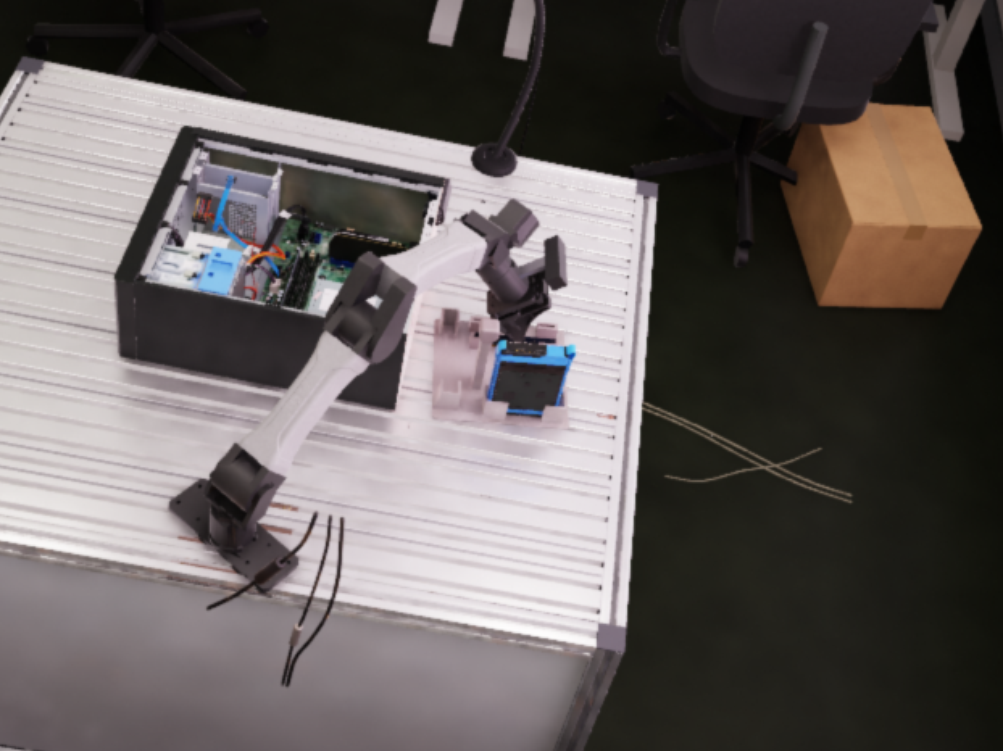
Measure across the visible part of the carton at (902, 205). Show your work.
True span: about 45.1 cm
Edge pixels: (797, 238), (964, 187)
Span in pixels = sqrt((964 - 797)^2 + (238 - 187)^2) = 175 px
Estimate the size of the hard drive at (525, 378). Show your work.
True span: about 11.1 cm
Edge pixels: (492, 376), (564, 381)
Span in pixels = sqrt((564 - 492)^2 + (381 - 376)^2) = 72 px
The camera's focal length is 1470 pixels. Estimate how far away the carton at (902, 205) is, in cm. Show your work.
Depth = focal length * true span / span in pixels = 1470 * 45.1 / 175 = 378.8 cm
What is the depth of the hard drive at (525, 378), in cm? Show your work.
Depth = focal length * true span / span in pixels = 1470 * 11.1 / 72 = 226.6 cm
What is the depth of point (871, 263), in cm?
366.1
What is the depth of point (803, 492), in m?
3.338
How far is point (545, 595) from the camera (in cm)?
210.2
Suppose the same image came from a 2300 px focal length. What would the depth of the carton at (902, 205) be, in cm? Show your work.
Depth = focal length * true span / span in pixels = 2300 * 45.1 / 175 = 592.7 cm
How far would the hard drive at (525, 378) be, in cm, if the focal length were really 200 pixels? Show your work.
Depth = focal length * true span / span in pixels = 200 * 11.1 / 72 = 30.8 cm
